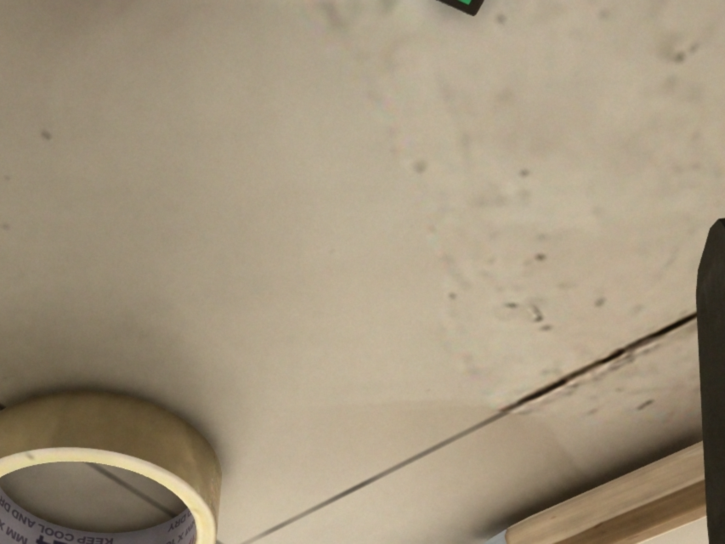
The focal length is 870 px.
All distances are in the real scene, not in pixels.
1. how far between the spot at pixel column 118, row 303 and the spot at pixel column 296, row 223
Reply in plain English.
Approximately 64 mm.
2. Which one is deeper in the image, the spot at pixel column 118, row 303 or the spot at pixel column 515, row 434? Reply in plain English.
My answer is the spot at pixel column 515, row 434.
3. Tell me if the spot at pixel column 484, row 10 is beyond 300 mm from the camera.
No
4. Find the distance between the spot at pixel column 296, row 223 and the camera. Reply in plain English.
259 mm.
